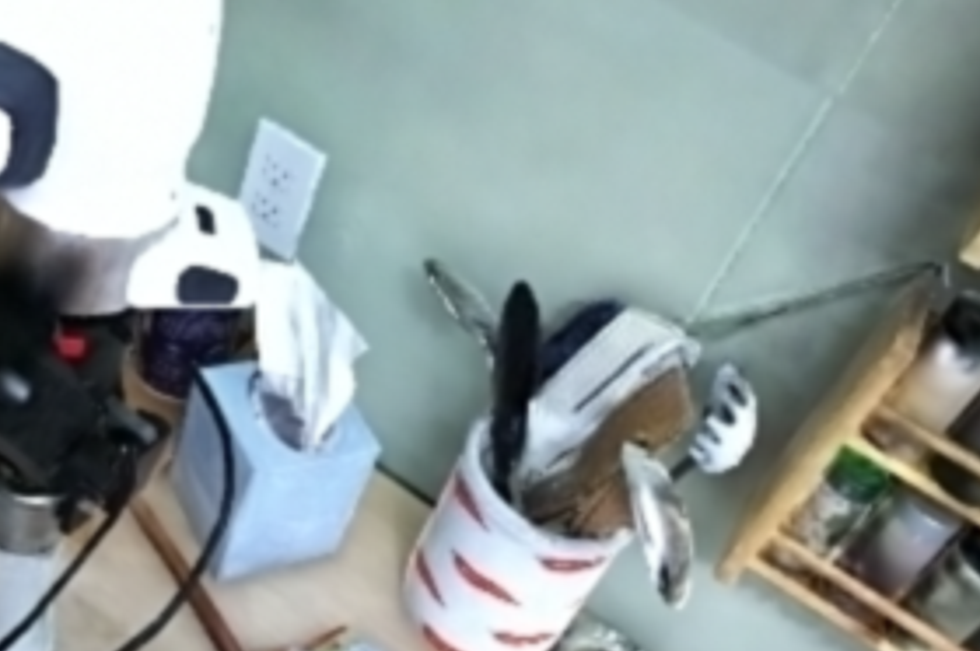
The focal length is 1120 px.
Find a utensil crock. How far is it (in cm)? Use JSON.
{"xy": [470, 558], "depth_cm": 83.2}
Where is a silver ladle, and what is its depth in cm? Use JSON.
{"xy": [663, 509], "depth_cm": 66.8}
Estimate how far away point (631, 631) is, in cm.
96.7
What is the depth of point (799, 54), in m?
0.70
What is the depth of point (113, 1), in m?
0.42
